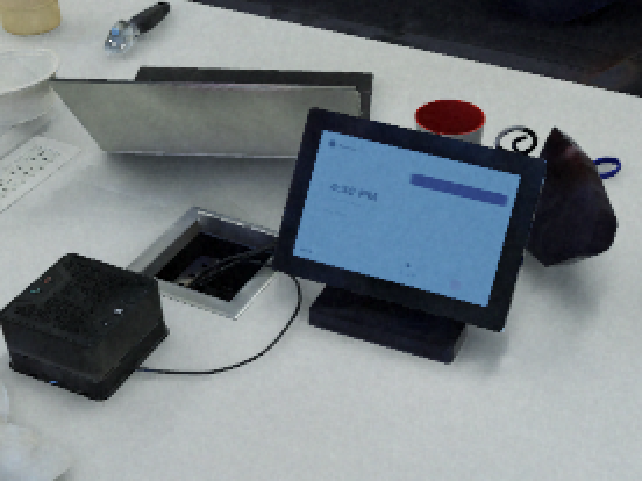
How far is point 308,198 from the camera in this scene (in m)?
1.130

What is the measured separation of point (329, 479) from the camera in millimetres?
968

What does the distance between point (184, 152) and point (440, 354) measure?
1.635 feet

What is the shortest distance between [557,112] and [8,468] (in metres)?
0.898

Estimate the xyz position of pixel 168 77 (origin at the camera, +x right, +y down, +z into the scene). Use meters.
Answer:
(-0.218, -0.233, 1.572)

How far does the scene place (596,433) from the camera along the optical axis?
1.001 metres

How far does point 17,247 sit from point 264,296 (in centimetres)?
30.8

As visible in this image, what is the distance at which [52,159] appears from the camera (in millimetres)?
1423

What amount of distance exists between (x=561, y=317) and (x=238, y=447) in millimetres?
385

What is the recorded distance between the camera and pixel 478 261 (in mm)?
1059

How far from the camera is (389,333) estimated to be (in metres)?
1.099

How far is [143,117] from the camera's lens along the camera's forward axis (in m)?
1.297

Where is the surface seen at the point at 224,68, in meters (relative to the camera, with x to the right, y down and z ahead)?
(-0.140, -0.251, 1.592)

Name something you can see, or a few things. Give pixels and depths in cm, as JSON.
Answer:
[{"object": "black box", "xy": [87, 321], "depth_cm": 105.2}, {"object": "touch screen tablet", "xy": [373, 228], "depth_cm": 110.1}, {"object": "white bowl", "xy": [24, 75], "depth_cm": 152.5}]

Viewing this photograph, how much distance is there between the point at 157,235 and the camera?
4.211ft
